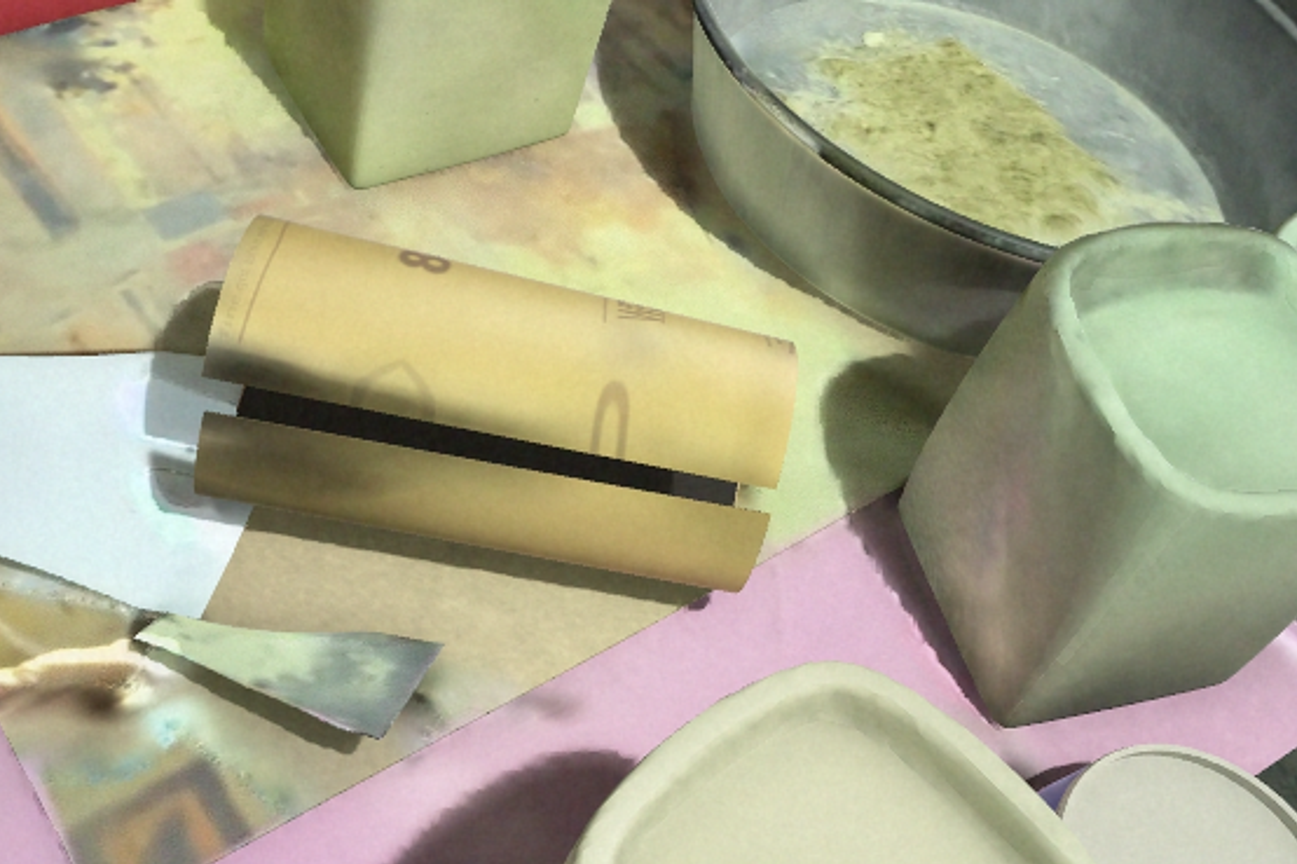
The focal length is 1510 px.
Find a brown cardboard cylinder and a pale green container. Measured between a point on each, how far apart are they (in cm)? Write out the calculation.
Brown cardboard cylinder: pixel (314, 331), depth ≈ 34.6 cm
Pale green container: pixel (1134, 427), depth ≈ 32.6 cm
Offset in the image plane ≈ 18.2 cm
Depth offset = 34.6 - 32.6 = 2.0 cm
Total distance = √(offset in the image plane² + depth offset²) = √(18.2² + 2.0²) = 18.3 cm
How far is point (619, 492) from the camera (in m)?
0.349
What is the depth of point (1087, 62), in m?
0.580
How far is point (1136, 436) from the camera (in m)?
0.324
